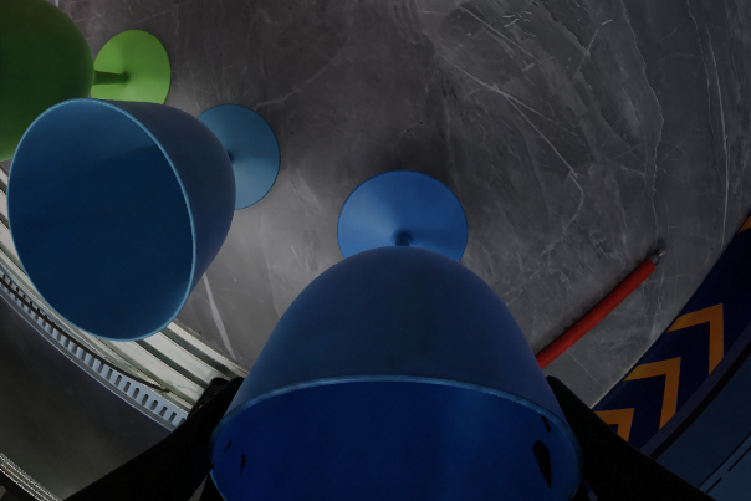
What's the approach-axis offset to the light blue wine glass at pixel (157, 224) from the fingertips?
I'd say 92 millimeters.
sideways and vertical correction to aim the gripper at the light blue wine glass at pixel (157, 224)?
You'd go 123 millimeters left and 3 millimeters up.
